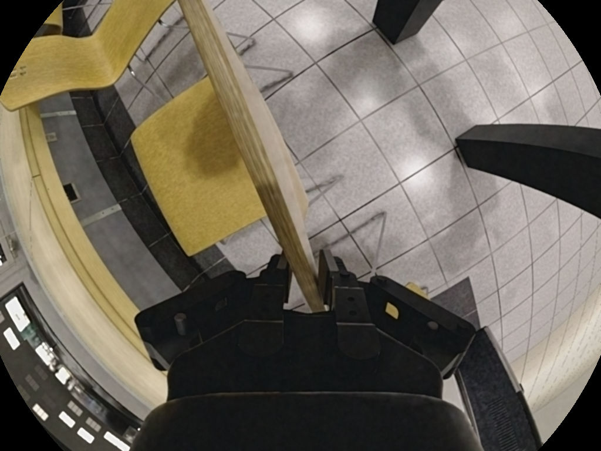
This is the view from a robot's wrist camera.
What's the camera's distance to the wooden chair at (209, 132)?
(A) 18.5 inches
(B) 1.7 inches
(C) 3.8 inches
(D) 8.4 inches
A
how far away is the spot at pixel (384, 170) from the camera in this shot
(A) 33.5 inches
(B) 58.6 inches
A
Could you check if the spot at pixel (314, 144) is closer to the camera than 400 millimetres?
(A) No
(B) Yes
A
